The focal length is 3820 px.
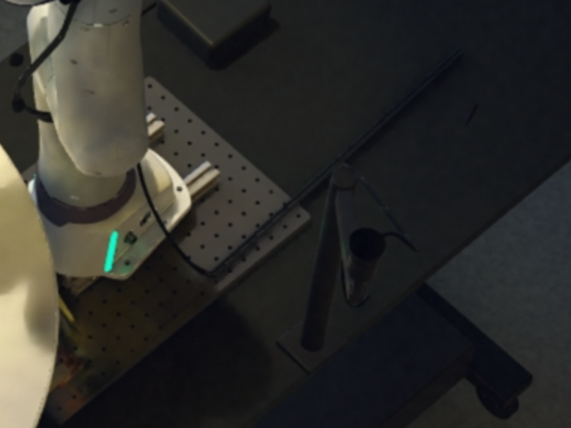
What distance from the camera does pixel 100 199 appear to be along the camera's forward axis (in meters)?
4.773

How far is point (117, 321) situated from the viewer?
16.040 ft

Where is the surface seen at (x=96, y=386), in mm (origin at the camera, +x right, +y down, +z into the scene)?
(-240, 219, 4833)

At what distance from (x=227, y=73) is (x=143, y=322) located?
420 millimetres

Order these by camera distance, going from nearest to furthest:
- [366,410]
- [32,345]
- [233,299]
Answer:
[32,345] → [233,299] → [366,410]

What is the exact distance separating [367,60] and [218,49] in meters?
0.210

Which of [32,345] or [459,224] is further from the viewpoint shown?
[459,224]

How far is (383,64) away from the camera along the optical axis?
516.1 centimetres

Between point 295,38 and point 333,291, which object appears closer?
point 333,291

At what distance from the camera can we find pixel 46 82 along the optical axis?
4622 millimetres

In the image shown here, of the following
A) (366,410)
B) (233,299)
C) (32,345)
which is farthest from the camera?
(366,410)

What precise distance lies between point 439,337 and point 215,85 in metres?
0.793

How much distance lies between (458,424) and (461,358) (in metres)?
0.200

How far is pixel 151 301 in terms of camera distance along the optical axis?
16.107 ft

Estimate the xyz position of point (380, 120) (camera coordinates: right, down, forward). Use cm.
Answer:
(12.7, -12.5, 509.1)

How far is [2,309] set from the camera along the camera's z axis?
4659mm

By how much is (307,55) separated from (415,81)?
0.149 m

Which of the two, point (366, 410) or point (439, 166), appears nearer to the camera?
point (439, 166)

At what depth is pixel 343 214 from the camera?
178.91 inches

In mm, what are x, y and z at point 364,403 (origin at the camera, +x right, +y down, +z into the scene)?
(117, 281, 5674)

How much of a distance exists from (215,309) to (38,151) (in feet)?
1.092

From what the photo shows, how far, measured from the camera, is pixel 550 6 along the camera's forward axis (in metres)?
5.238

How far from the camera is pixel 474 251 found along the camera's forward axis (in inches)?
239.52
